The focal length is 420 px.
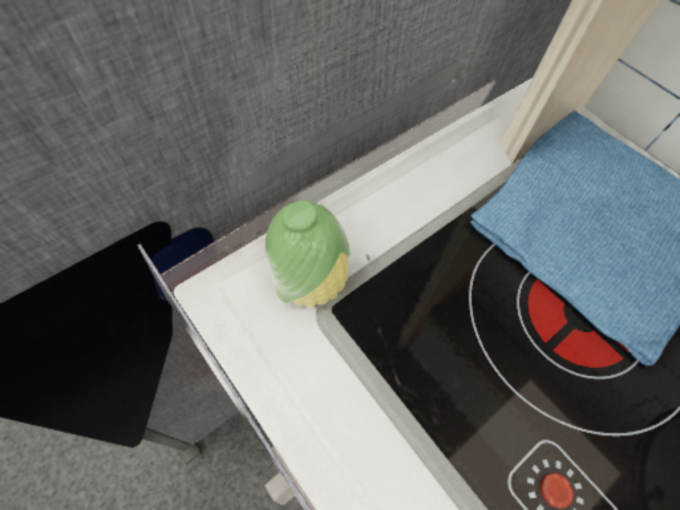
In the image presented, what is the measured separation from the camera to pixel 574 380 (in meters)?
0.189

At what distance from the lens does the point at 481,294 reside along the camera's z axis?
0.208 meters

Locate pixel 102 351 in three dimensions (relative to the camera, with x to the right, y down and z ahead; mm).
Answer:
(-193, 78, 343)

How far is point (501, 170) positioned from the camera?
0.829ft

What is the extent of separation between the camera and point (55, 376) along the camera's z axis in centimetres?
32.7

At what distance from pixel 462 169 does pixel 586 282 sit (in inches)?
3.60

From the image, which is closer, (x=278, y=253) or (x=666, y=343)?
(x=278, y=253)

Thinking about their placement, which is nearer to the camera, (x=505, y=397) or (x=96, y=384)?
(x=505, y=397)

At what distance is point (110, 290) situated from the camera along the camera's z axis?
0.295 metres

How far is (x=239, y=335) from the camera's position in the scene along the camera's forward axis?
0.197 metres

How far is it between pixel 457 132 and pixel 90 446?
2.670ft

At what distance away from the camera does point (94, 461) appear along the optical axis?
0.733 metres

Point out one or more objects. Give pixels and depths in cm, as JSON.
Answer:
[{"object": "blue cloth", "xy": [550, 210], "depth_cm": 23.0}, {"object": "green vegetable", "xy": [316, 254], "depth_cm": 17.2}]

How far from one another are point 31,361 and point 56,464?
0.585 metres

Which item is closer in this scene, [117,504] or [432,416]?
[432,416]

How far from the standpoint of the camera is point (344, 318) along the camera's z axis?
19.9 cm

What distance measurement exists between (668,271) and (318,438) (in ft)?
0.630

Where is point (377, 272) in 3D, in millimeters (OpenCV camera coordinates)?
(19, 9, 211)
